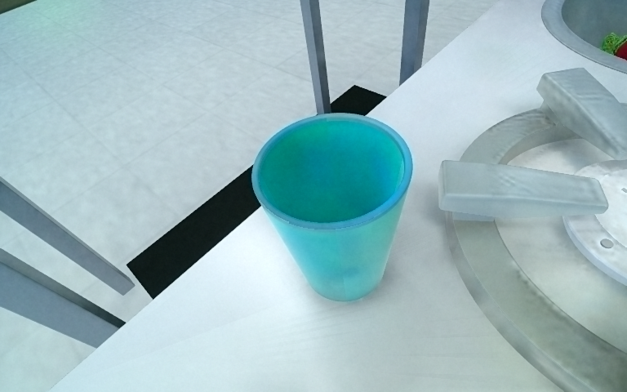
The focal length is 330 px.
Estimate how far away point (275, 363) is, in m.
0.105
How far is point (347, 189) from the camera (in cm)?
11.4
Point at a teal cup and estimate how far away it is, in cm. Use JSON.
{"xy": [345, 204], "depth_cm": 11.9}
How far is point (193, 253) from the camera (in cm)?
73.7
